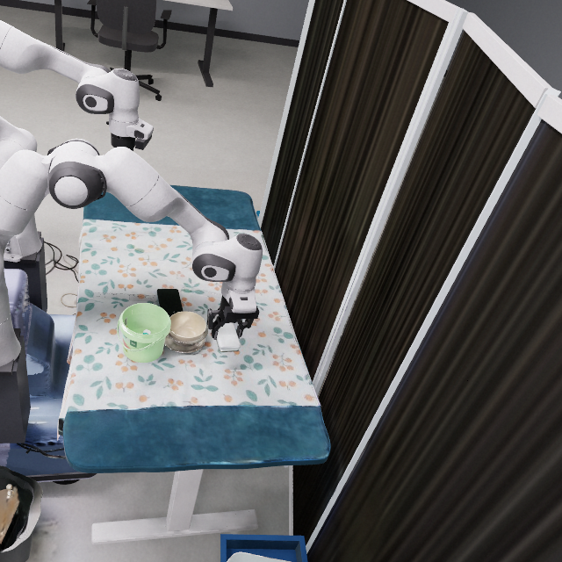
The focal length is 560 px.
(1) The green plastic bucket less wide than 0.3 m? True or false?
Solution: true
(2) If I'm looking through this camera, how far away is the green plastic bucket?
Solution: approx. 1.57 m
